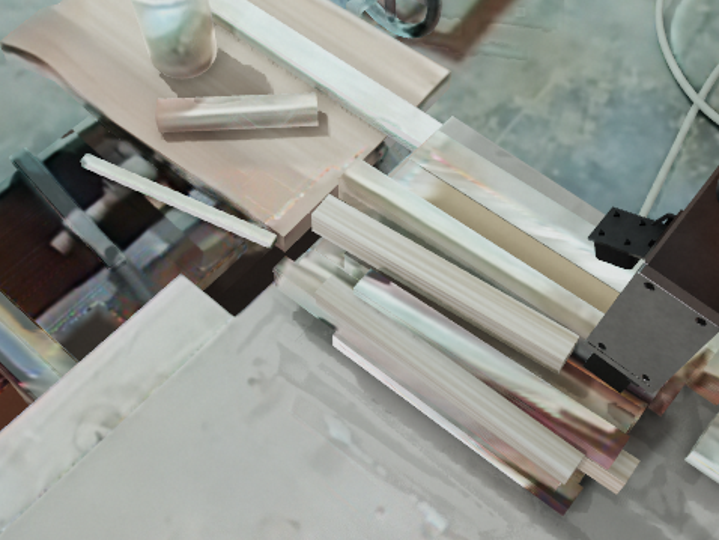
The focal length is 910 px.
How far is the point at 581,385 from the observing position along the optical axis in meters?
0.594

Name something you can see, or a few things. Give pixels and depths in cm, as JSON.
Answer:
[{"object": "long pale slat", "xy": [265, 35], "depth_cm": 127.7}, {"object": "clear jar", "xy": [172, 38], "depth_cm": 120.0}]

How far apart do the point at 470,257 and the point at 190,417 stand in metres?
0.225

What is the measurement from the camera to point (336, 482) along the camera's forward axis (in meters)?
0.611

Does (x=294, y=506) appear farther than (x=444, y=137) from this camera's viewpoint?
No

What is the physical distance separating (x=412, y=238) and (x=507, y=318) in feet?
0.305

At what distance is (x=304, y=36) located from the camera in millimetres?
1324

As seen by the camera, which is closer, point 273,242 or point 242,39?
point 273,242

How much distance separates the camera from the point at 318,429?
0.631 meters

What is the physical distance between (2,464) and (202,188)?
0.621 metres

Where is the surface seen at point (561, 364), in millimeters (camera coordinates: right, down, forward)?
(130, 61, 585)

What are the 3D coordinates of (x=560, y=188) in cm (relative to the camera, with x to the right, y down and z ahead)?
(16.3, -6.6, 74.2)

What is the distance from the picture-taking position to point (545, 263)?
0.635 metres

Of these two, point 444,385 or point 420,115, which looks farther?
point 420,115

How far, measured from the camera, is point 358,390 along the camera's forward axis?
0.647 m

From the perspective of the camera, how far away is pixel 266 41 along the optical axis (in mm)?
1273

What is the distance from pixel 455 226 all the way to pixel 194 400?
222 mm

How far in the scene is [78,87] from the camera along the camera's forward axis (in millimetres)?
1270
